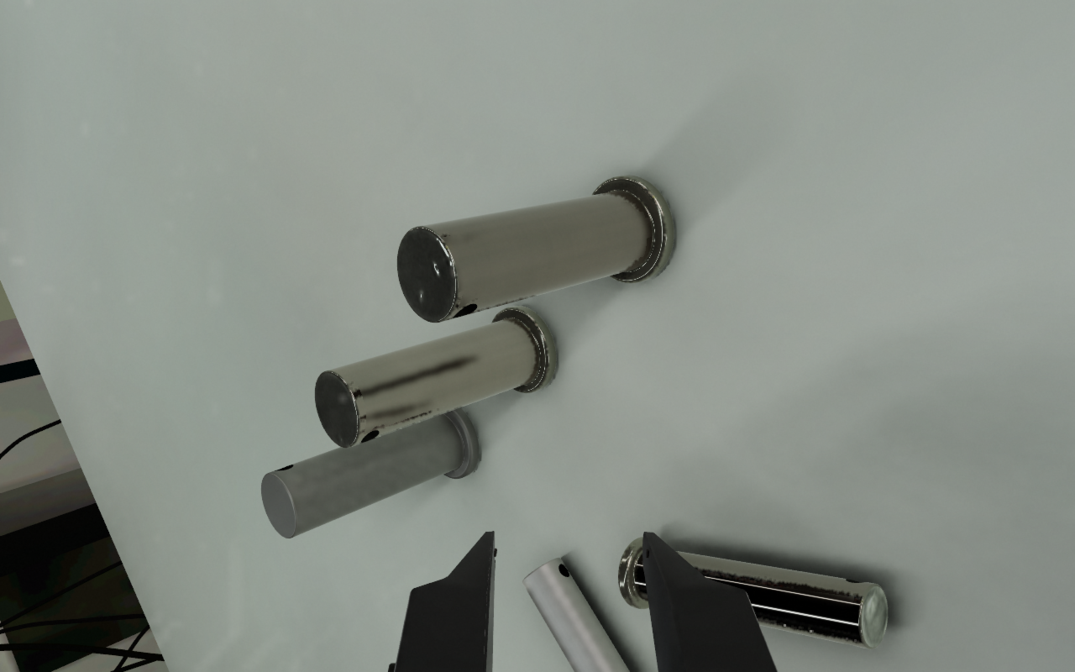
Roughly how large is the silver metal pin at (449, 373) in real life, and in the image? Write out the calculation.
Physical size ≈ 6.7 cm
Opposite edges: (319, 417), (553, 339)
Apparent size = √((553 − 319)² + (417 − 339)²) = 247 px
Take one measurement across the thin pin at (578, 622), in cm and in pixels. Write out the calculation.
Physical size ≈ 1.3 cm
Opposite edges: (554, 637), (594, 613)
Apparent size = √((594 − 554)² + (637 − 613)²) = 47 px
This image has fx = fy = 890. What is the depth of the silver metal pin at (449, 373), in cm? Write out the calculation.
Depth = focal length × physical size / apparent size = 890 × 6.7 / 247 = 24.1 cm
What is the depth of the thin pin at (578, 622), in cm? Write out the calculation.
Depth = focal length × physical size / apparent size = 890 × 1.3 / 47 = 24.6 cm
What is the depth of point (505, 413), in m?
0.274
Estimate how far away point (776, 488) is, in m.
0.208
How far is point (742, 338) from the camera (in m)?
0.206
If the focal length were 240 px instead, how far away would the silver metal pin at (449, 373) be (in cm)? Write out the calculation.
Depth = focal length × physical size / apparent size = 240 × 6.7 / 247 = 6.5 cm
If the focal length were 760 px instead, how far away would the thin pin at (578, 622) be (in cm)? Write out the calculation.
Depth = focal length × physical size / apparent size = 760 × 1.3 / 47 = 21.0 cm
